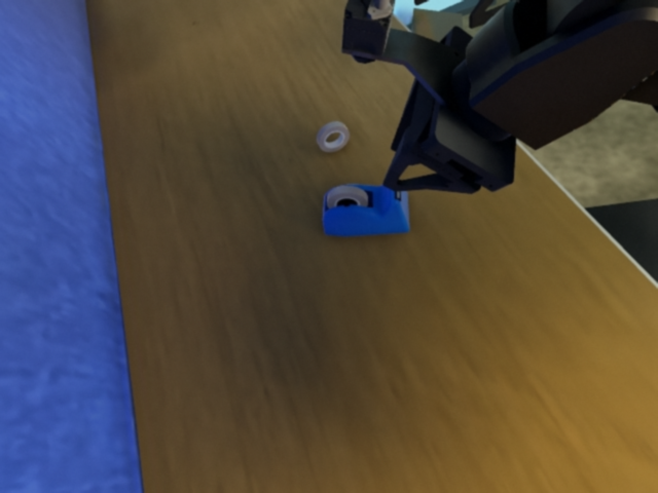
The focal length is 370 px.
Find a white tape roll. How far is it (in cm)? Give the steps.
Pixel: (326, 133)
Endpoints: (318, 143), (347, 129)
Apparent size = sqrt((347 - 318)**2 + (143 - 129)**2) = 32 px
Actual size ~ 4.3 cm
Distance from the camera = focal length * actual size / apparent size = 370 * 4.3 / 32 = 49.7 cm
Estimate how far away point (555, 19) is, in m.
0.17
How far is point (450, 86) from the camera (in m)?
0.23
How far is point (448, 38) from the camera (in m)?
0.25
